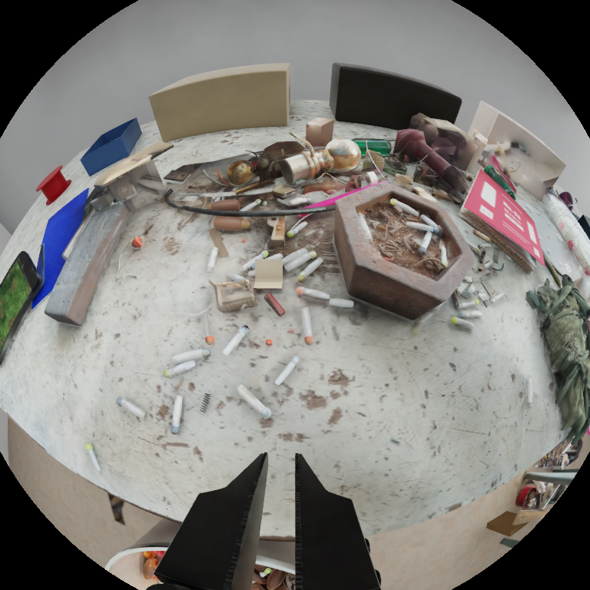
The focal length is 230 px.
Prompt: How far forward must the end effector still travel before its fingertips come level with the brown hexagonal container seen at 385,283? Measure in cm.
Response: 5.9

Prompt: How far ahead along the tool axis is the angular block seen at 134,181 from the TCP? Measure in cm.
Response: 11.1

Prompt: How far away from the fingertips is the point at 431,207? Measure in cm.
Response: 20.7

Prompt: Teleop check: in the wrist view, should I jog up or down to line up with the brown hexagonal container seen at 385,283, and how far? Measure in cm. Use signs: + is down.
Response: -7.3

Prompt: Can you tell me the distance from the gripper's fingers to the carton seen at 264,99? Measure in cm.
Response: 44.4

